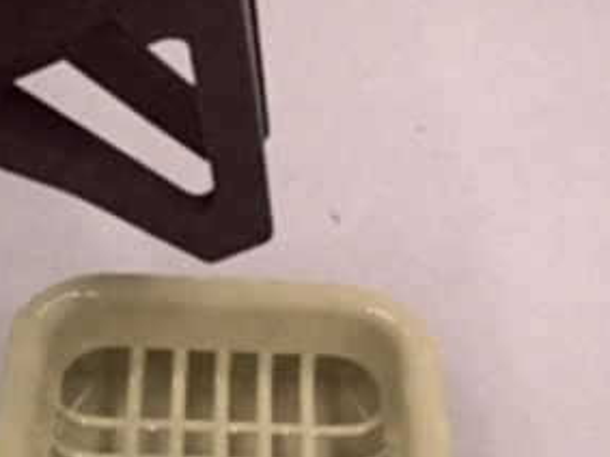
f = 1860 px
The range from the camera to the light green soap dish at (391, 335) is 0.378 m.
The estimated distance from the spot at pixel (606, 173) to the light green soap dish at (391, 335) is 0.122 m.
The distance from the camera to the spot at pixel (225, 317) comes out to 0.382 m.
